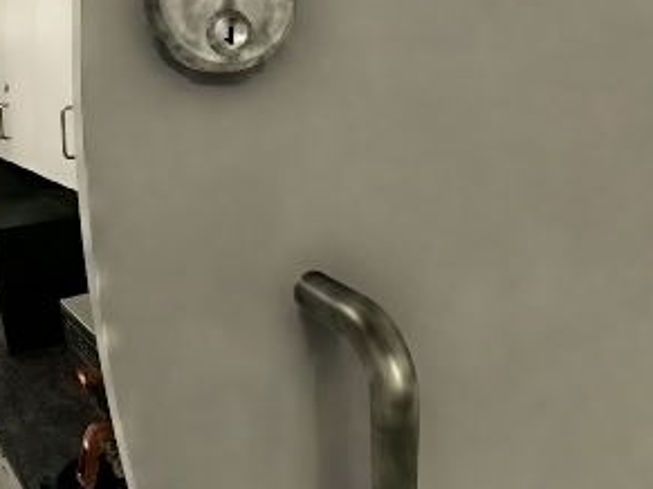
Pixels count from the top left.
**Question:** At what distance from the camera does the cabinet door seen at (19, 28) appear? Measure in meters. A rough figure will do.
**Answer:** 1.50m

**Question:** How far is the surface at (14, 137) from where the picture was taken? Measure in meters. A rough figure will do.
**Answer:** 1.65m

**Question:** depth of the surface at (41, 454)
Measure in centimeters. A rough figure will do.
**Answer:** 106cm

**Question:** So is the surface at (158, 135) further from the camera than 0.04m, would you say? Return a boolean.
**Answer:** true

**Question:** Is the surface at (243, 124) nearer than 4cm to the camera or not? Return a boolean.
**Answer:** false

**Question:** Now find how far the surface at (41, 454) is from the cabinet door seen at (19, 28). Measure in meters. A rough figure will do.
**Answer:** 1.14m

